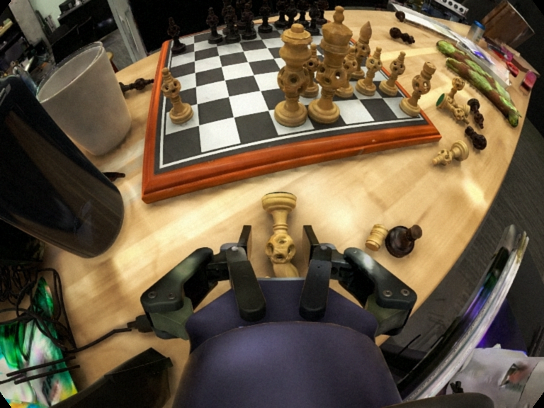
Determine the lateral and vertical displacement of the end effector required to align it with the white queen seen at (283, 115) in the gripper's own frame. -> Right 0.7 cm / up 10.2 cm
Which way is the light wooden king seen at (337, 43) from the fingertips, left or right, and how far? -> Right 4.9 cm
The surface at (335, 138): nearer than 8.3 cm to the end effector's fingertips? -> No
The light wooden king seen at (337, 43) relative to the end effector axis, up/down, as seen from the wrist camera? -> Up 16.3 cm
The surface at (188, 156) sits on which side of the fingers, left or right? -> Left
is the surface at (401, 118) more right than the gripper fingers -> Yes
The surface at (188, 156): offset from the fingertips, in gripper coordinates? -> Left 8.8 cm / up 6.3 cm / forward 4.5 cm
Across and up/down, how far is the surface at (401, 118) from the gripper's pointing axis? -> Right 15.9 cm / up 11.2 cm
